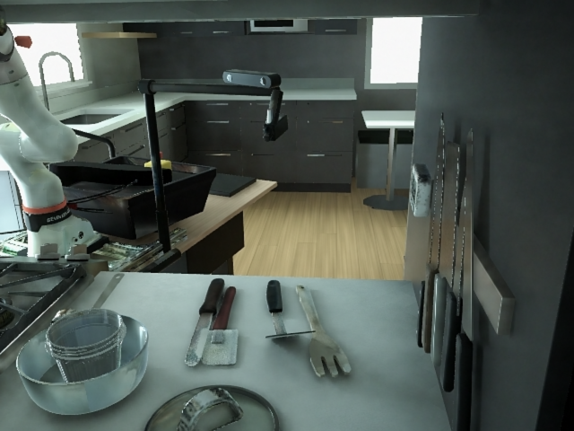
Input: Is the scraper seen at (225, 354) less than 40 centimeters away from where the picture was taken? Answer in JSON.
Output: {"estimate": false}
Input: Tell me the distance from the camera to the knife seen at (452, 316). Report lengths in cm. Answer in JSON.
Output: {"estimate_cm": 57.1}
Input: Which one's further back, point (143, 400) or point (412, 254)? Answer in JSON.
Output: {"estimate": "point (412, 254)"}
Input: Need depth of point (221, 406) from the camera. Report lengths in cm. Answer in JSON.
Output: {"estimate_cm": 66.0}
